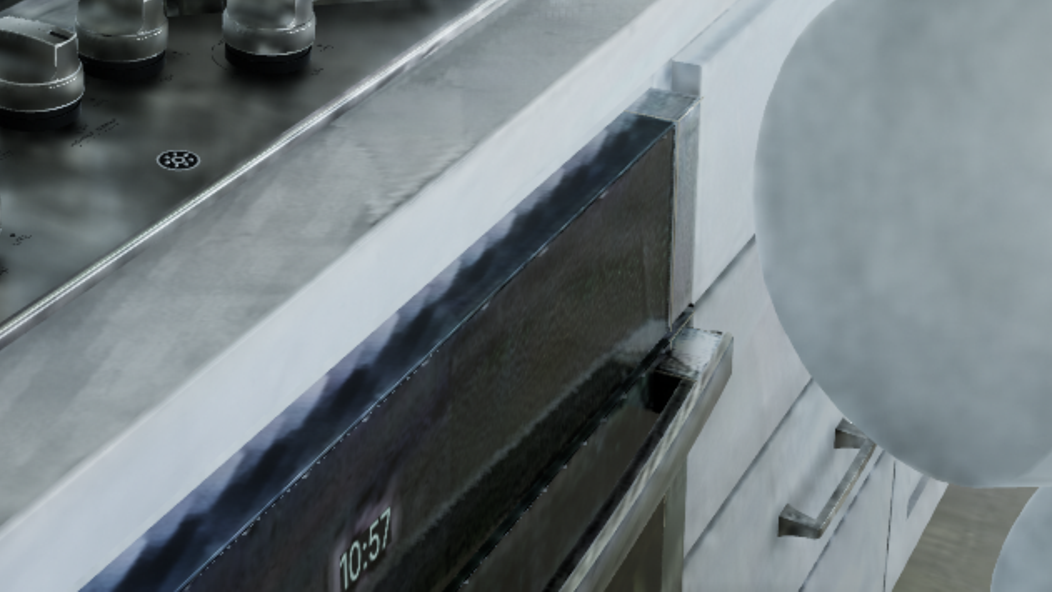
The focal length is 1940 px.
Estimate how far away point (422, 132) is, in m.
0.84
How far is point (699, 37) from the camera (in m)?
1.15
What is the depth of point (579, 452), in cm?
101.0
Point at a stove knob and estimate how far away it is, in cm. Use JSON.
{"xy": [285, 22], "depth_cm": 87.4}
